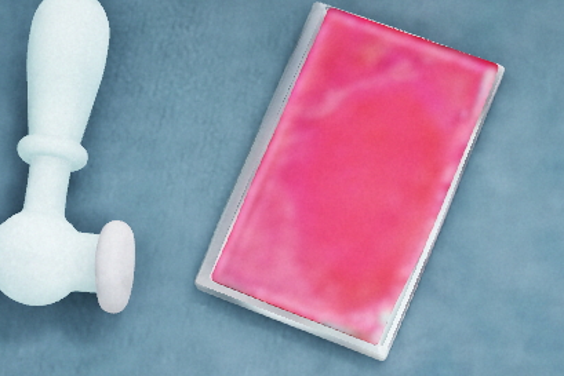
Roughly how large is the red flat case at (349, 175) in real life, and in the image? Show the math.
Real size ≈ 12.2 cm
Edge pixels: (288, 324), (408, 33)
Apparent size = sqrt((408 - 288)^2 + (324 - 33)^2) = 315 px
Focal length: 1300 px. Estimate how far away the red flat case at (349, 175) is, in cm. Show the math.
Distance from the camera = focal length * real size / apparent size = 1300 * 12.2 / 315 = 50.3 cm
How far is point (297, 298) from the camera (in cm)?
48.6
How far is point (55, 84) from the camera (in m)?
0.492
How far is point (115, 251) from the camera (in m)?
0.474
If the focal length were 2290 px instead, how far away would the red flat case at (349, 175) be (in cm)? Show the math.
Distance from the camera = focal length * real size / apparent size = 2290 * 12.2 / 315 = 88.7 cm
